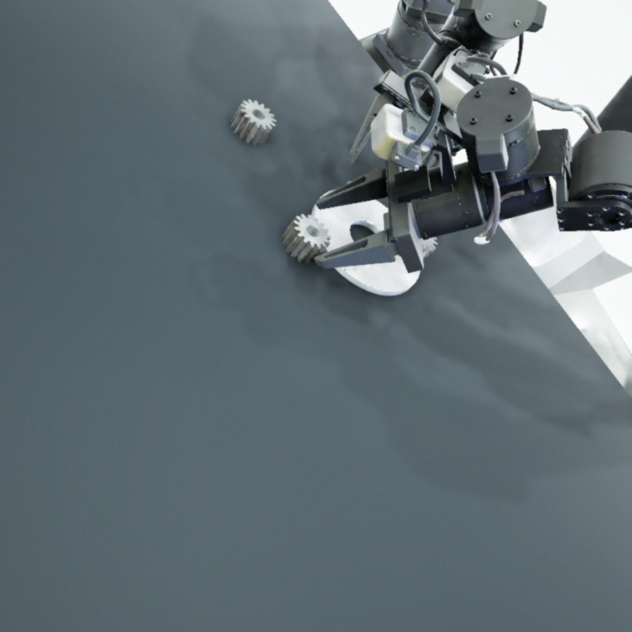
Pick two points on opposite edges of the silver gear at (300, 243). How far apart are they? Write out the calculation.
Actual span ≈ 4.4 cm
Opposite edges: (291, 255), (319, 223)
Apparent span = √((319 − 291)² + (255 − 223)²) = 43 px
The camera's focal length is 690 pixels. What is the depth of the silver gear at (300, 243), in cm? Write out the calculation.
Depth = focal length × actual span ÷ apparent span = 690 × 4.4 ÷ 43 = 70.6 cm
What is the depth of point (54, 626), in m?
0.397
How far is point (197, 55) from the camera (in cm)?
77.4
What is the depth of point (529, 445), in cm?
70.8
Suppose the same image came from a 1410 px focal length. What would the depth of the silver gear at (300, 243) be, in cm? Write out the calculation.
Depth = focal length × actual span ÷ apparent span = 1410 × 4.4 ÷ 43 = 144.3 cm
